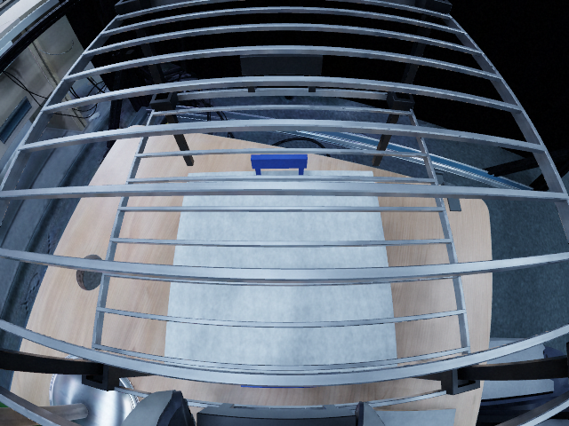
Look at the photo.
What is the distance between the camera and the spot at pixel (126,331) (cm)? Close to 28.5 centimeters.
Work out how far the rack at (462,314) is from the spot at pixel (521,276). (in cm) Roughly 120.5 centimeters in a straight line.
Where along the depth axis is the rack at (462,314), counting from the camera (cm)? That's 11.8 centimeters.
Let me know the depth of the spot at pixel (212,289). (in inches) The spot at pixel (212,289) sits about 9.3 inches away.
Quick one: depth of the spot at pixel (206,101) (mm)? About 1318 millimeters from the camera.
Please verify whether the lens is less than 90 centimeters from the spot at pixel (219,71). No
